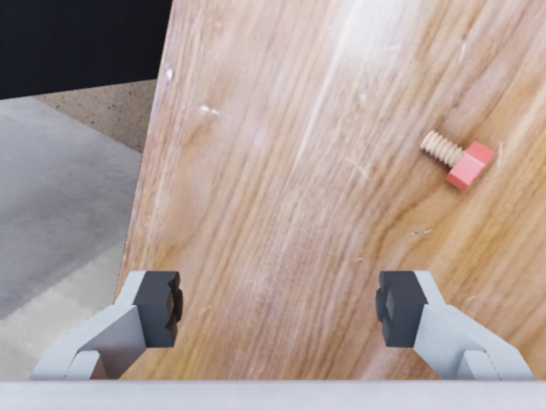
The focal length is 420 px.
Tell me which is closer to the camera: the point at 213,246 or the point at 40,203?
the point at 213,246

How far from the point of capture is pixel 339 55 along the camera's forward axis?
23.8 centimetres

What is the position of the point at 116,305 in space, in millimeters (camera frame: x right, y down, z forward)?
(-44, 28, 116)

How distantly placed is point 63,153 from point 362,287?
115.1 centimetres

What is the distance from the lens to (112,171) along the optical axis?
1.21 metres

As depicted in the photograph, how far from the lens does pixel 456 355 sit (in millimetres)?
110

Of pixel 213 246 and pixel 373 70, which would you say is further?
pixel 213 246

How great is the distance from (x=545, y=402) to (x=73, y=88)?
0.57m

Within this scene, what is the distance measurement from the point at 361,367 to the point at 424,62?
215mm

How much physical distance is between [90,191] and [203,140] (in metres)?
0.91

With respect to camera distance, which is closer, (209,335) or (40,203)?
(209,335)

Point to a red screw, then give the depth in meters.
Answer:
(469, 166), 0.215 meters

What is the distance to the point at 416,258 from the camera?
26.6 cm

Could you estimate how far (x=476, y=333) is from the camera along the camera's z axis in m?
0.11

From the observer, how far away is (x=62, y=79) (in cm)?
50.6

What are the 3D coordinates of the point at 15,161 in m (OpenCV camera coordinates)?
(-0.674, -0.115, 1.089)

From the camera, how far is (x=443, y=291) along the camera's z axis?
0.27 meters

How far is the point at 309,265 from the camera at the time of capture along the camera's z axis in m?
0.29
